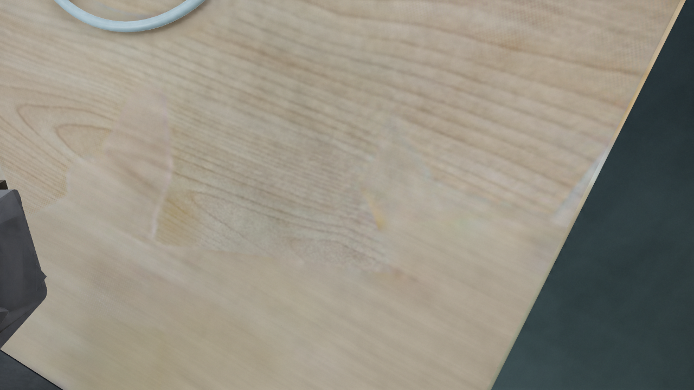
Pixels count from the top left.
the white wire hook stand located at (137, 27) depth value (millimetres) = 302
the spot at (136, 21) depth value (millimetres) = 302
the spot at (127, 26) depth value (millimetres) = 303
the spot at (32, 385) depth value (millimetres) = 677
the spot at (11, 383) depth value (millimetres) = 663
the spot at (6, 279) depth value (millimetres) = 66
